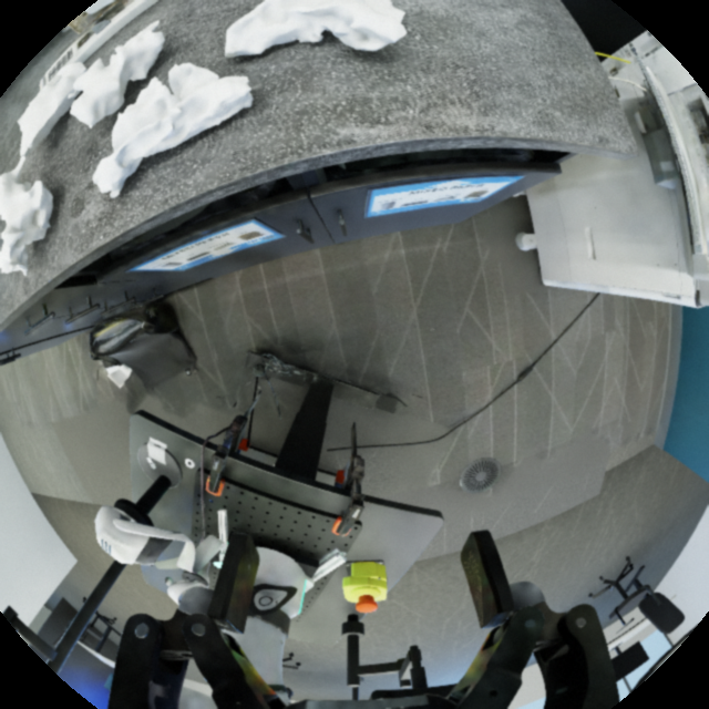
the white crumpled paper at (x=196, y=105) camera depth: 18.3 centimeters
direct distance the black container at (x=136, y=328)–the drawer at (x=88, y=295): 45.5 centimeters
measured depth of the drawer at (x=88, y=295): 49.0 centimeters
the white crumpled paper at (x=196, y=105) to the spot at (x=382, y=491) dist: 147.1 centimeters
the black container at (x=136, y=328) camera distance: 90.3 centimeters
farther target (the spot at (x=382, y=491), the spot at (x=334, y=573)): The spot at (x=382, y=491)
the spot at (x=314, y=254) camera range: 107.8 centimeters
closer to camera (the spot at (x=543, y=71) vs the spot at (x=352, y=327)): The spot at (x=543, y=71)
